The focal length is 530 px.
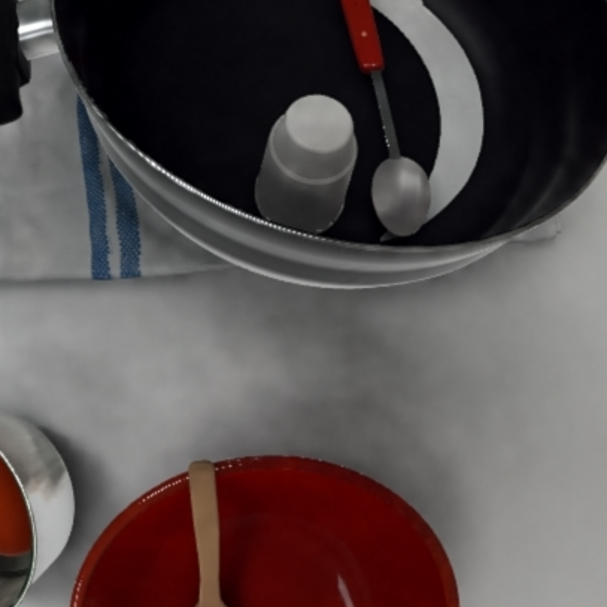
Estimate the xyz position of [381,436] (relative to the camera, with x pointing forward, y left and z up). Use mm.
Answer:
(256, -39, -65)

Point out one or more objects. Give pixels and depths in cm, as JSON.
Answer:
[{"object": "red handled utensil", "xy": [397, 185], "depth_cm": 26.7}]

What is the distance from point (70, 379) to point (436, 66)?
0.27m

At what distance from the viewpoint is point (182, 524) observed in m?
0.22

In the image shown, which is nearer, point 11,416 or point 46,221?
point 11,416

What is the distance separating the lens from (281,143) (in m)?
0.20

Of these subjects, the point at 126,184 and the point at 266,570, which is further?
the point at 126,184

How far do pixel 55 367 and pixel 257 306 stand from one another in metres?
0.10

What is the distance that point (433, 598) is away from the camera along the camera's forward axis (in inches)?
7.94

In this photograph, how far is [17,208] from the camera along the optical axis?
0.24m

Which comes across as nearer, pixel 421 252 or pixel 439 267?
pixel 421 252

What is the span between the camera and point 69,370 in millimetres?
240

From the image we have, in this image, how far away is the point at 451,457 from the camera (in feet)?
0.85

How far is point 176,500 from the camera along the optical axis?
199mm

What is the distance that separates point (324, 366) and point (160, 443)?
0.09 metres

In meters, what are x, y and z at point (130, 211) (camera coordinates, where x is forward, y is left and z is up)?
(0.251, 0.085, 0.046)

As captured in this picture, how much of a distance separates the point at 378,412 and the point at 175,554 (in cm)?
11.9

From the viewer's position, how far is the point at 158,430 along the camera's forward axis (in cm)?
24.1
